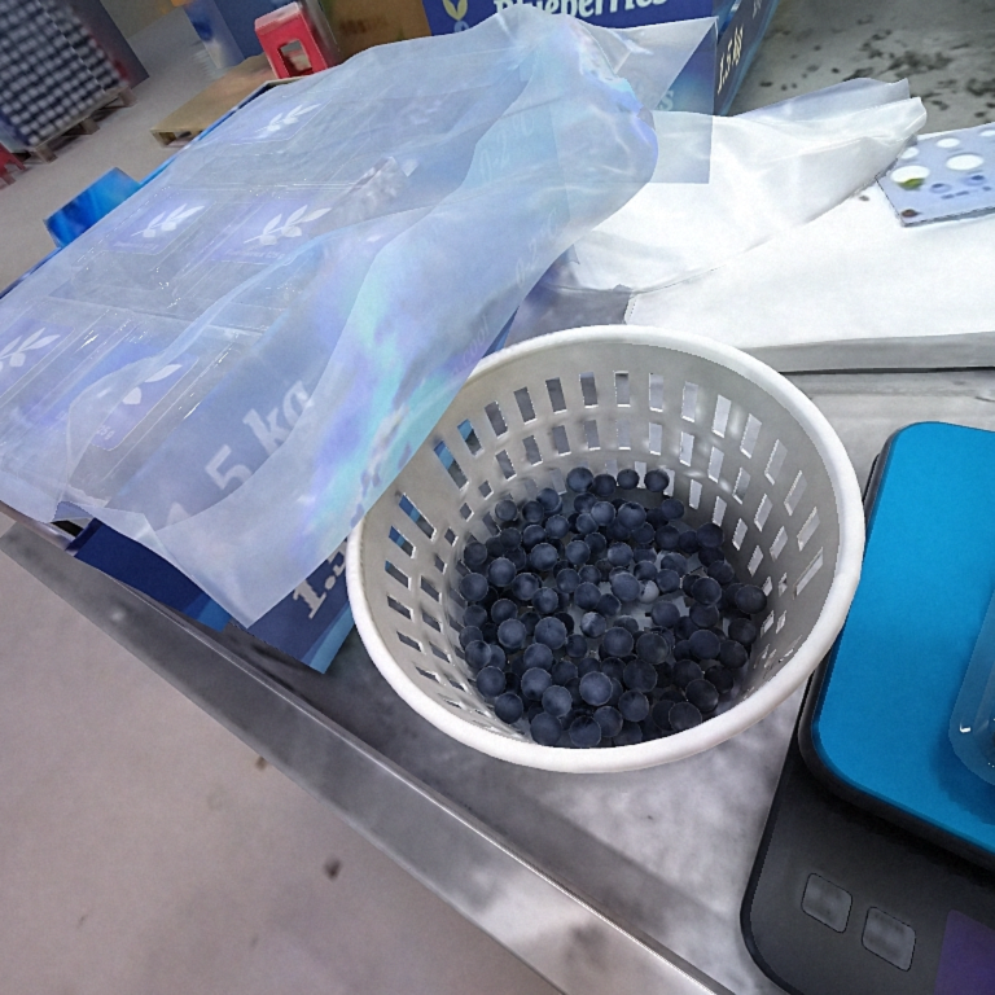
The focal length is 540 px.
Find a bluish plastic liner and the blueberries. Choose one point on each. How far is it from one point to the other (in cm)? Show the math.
Bluish plastic liner: pixel (347, 281), depth ≈ 19.8 cm
Blueberries: pixel (643, 678), depth ≈ 23.9 cm
Difference in the image plane ≈ 19.9 cm
Depth difference = 23.9 - 19.8 = 4.1 cm
Straight-line distance = sqrt(difference in the image plane^2 + depth difference^2) = sqrt(19.9^2 + 4.1^2) = 20.3 cm
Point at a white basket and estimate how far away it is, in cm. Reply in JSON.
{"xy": [737, 371], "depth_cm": 21.2}
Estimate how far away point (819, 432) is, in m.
0.18
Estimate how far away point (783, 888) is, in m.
0.20
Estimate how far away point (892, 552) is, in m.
0.23
